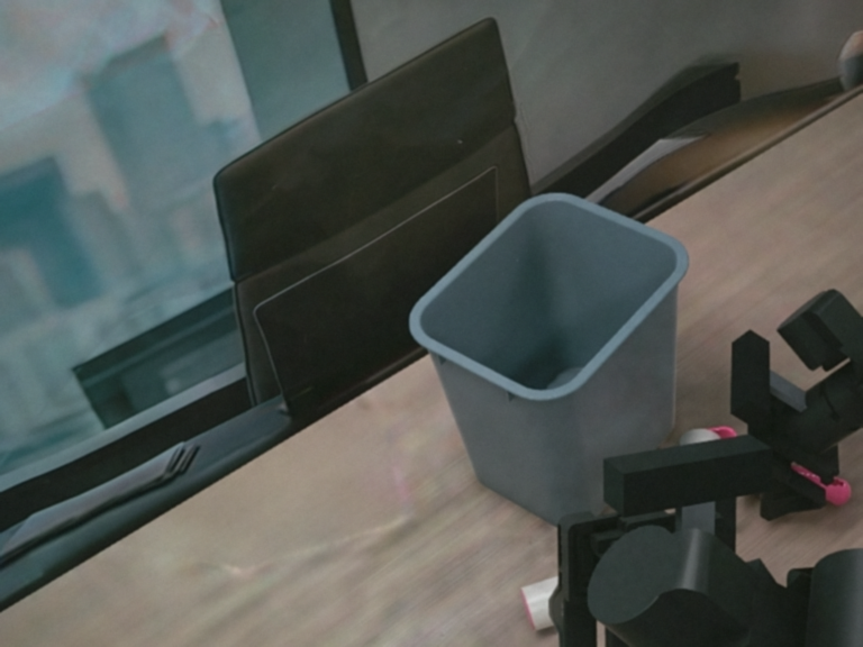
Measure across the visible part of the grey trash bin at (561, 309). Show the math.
Actual size ≈ 30.1 cm
Edges: (467, 455), (661, 232)
Size in pixels = √((661 - 467)² + (455 - 232)²) = 296 px
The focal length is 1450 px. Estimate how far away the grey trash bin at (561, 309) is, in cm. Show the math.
Distance = focal length · actual size / size in pixels = 1450 · 30.1 / 296 = 147.4 cm
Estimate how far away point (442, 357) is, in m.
1.37
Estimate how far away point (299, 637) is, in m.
1.45
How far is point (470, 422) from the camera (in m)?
1.45
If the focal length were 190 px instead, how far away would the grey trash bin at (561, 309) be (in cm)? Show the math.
Distance = focal length · actual size / size in pixels = 190 · 30.1 / 296 = 19.3 cm
